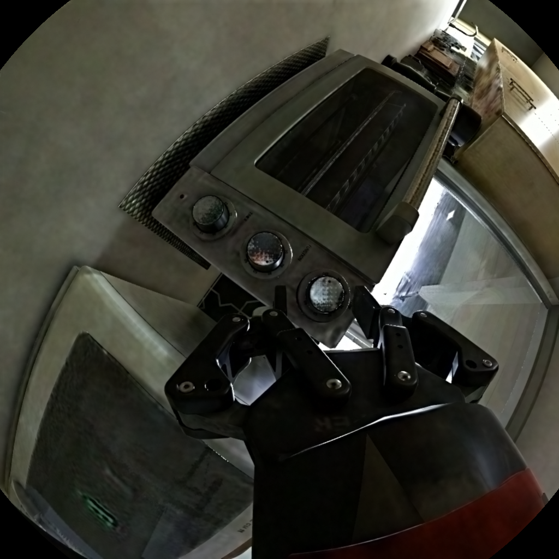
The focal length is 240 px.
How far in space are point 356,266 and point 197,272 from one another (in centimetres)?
39.2

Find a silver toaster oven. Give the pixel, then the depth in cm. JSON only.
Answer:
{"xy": [303, 156], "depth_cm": 22.7}

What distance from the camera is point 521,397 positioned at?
25.46 inches

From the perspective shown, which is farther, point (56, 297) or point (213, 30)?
point (56, 297)

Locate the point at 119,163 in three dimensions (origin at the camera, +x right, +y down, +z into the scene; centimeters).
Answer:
(-14.7, -10.7, 17.0)

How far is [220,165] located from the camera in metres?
0.219

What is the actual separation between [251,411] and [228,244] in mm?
161

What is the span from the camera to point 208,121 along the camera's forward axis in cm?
23.1

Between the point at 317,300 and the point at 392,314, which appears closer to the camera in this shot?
the point at 392,314

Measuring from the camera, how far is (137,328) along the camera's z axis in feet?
0.536

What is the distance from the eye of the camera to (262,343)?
119 mm

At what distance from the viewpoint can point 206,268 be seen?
0.531 metres

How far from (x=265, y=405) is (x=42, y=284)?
0.241m

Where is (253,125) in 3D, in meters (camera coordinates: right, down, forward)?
(-0.030, -0.176, 0.235)

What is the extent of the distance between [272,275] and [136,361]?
0.427 feet

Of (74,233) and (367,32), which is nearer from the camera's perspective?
(74,233)

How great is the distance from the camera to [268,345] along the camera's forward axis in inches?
4.73

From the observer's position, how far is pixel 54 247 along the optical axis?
14.9 cm
